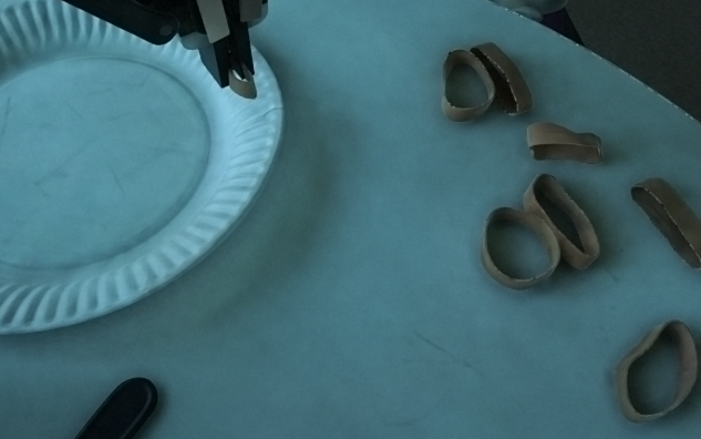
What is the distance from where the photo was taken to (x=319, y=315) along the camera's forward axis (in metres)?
0.309

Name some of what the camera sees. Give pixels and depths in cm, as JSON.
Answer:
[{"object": "black plastic knife", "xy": [135, 394], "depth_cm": 28.6}, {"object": "rubber band", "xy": [558, 197], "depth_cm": 33.9}]

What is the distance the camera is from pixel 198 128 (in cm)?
35.8

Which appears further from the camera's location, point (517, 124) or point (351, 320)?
point (517, 124)

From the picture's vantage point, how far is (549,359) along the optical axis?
11.89 inches

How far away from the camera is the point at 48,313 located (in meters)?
0.285

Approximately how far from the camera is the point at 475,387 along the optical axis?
0.295 m

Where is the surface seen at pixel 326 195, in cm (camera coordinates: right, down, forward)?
(-1.3, -1.3, 34.3)

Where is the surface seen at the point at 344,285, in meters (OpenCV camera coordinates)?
(-0.002, 0.032, 0.317)

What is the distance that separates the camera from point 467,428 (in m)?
0.286

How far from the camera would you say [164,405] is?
28.7 centimetres

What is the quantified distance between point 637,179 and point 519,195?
0.237 ft

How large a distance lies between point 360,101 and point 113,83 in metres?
0.145

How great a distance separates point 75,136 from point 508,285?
9.68 inches

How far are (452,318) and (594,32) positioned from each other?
192.8cm

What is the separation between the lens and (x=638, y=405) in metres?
0.293

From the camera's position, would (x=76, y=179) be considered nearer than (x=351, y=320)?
No
